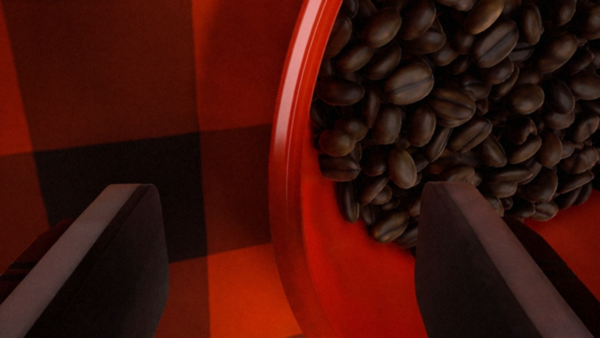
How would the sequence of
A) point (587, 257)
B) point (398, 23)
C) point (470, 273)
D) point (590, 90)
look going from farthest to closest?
point (587, 257) → point (590, 90) → point (398, 23) → point (470, 273)

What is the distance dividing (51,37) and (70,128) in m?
0.022

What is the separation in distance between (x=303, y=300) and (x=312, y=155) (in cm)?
4.2

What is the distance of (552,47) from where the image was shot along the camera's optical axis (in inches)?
4.46

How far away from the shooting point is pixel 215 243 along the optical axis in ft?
0.467

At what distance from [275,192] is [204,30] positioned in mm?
59

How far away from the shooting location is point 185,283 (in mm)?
144

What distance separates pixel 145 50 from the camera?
0.375 ft

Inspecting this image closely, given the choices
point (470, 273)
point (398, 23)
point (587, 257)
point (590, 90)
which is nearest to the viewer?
point (470, 273)

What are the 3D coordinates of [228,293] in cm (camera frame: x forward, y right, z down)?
(15.1, -2.3, 4.0)

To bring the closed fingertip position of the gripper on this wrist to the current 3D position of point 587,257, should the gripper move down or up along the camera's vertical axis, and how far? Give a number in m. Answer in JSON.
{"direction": "down", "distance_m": 0.019}

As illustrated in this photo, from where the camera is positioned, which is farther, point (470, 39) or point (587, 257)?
point (587, 257)

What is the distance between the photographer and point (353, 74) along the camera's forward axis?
4.37 inches

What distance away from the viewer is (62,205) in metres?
0.122

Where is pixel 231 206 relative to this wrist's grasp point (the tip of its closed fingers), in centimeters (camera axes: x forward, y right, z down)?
(6.1, -1.8, 0.1)

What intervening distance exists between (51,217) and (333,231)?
0.074 metres

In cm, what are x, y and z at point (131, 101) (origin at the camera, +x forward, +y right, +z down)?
(11.8, -4.2, -1.7)

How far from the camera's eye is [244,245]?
146 mm

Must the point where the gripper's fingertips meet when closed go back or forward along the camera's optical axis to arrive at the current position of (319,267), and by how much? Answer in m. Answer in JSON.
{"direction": "forward", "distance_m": 0.023}

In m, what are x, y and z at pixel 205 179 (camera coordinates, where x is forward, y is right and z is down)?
(0.133, -0.026, 0.003)

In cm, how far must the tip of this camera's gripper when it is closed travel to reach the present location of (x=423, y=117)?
5.4

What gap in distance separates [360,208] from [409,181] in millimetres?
22

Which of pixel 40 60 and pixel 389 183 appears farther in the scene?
pixel 389 183

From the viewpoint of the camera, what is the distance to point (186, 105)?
0.403 feet

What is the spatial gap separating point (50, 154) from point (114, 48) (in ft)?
0.101

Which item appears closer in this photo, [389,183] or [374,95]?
[374,95]

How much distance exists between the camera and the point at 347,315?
10.8cm
